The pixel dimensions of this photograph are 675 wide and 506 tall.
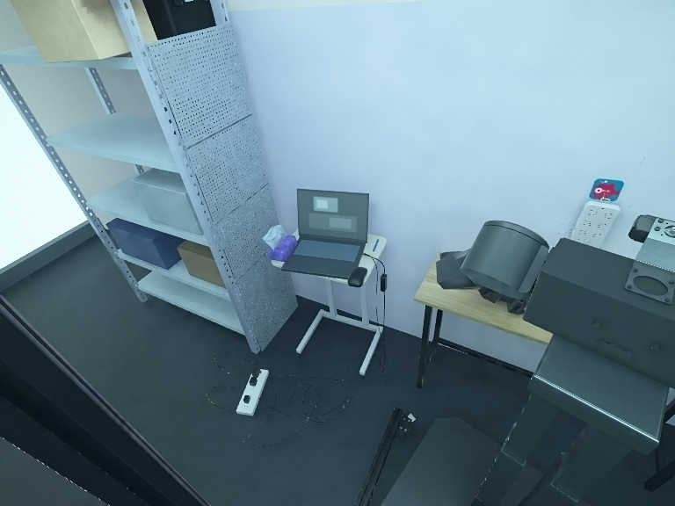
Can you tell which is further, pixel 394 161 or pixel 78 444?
pixel 394 161

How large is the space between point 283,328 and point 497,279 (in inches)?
66.66

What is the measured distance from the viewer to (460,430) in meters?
1.36

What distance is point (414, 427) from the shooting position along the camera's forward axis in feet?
5.31

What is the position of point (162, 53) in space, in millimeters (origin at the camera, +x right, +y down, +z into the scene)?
(-539, -614, 1080)

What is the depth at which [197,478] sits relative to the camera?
1529mm

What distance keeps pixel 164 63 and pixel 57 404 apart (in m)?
1.18

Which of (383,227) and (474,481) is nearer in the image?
(474,481)

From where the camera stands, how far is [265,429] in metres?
1.67

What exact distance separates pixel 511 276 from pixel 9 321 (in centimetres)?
61.8

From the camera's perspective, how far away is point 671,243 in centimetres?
52.1

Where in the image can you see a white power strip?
(598,214)

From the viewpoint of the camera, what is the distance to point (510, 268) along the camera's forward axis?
0.59 metres

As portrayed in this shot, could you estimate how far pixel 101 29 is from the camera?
1006 millimetres

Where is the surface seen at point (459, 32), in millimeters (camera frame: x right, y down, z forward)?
(347, -627, 1001)

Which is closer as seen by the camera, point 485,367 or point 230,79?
point 230,79

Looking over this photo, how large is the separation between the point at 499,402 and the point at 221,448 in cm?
132.1

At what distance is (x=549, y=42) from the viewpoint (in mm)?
922
